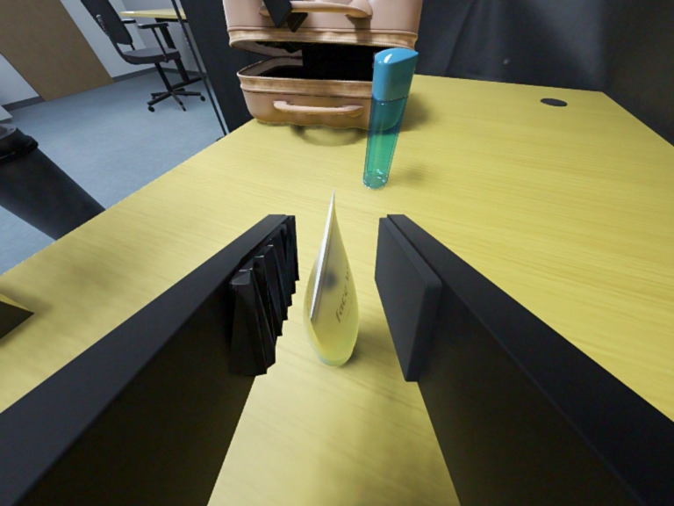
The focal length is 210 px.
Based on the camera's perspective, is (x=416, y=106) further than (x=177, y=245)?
Yes

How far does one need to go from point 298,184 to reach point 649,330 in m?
0.375

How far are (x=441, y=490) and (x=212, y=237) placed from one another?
0.276 meters

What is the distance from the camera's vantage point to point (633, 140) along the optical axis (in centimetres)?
38.9

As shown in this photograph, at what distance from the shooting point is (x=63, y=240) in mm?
232

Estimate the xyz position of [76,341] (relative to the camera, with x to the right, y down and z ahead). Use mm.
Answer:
(-207, 70, 166)

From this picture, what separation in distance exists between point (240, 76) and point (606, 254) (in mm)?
572

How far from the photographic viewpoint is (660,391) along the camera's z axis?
14.7 centimetres

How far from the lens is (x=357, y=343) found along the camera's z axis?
0.544 ft

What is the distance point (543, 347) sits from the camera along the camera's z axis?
0.076ft

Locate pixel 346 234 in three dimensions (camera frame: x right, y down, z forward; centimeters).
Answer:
(1.1, -2.2, 23.9)

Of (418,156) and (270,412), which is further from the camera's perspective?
(418,156)

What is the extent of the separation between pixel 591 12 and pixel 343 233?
39.53 inches

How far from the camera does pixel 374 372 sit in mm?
153

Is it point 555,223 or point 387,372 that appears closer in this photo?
point 387,372

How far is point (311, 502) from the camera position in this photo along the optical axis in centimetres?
11.5

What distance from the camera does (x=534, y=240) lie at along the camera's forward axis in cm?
23.4

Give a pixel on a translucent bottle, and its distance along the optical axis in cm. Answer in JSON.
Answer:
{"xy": [377, 142], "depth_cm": 24.1}
